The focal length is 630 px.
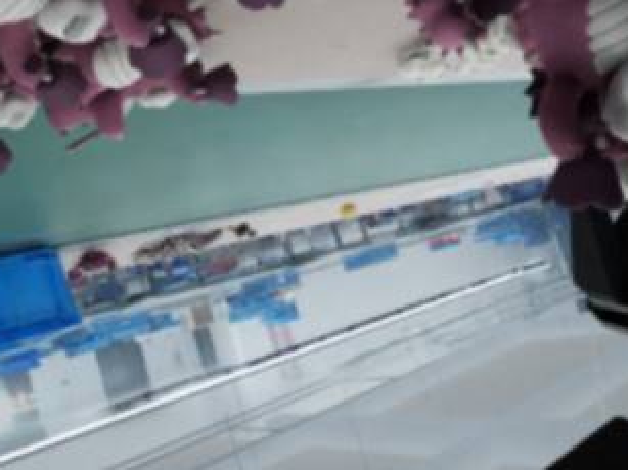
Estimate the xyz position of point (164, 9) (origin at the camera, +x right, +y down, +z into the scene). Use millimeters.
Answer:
(-69, -106, 297)

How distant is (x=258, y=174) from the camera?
84.5 cm

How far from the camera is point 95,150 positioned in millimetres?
547

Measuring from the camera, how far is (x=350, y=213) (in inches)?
56.06

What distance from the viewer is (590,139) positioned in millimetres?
165

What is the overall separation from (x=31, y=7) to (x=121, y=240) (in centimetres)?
85.3

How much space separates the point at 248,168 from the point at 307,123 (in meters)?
0.16

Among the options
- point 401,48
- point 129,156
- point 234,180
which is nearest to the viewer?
point 401,48

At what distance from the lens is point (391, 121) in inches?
29.25

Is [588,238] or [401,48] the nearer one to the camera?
[588,238]

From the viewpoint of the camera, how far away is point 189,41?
303 millimetres

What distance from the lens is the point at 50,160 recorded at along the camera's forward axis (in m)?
0.54

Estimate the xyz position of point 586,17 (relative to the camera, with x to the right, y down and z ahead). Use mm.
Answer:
(75, -60, 167)

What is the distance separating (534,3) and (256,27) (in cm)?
22.7

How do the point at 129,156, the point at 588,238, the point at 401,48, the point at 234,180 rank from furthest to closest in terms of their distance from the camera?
the point at 234,180, the point at 129,156, the point at 401,48, the point at 588,238

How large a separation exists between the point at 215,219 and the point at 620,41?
3.227ft

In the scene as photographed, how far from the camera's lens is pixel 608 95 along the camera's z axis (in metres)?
0.17

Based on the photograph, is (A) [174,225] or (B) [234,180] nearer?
(B) [234,180]

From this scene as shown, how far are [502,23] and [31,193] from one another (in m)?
0.46

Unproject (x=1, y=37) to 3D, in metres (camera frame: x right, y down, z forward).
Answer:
(-0.121, -0.077, 0.253)

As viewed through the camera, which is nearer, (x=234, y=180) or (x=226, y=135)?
(x=226, y=135)

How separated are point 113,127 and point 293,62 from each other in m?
0.16

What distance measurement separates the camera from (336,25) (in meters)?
0.40
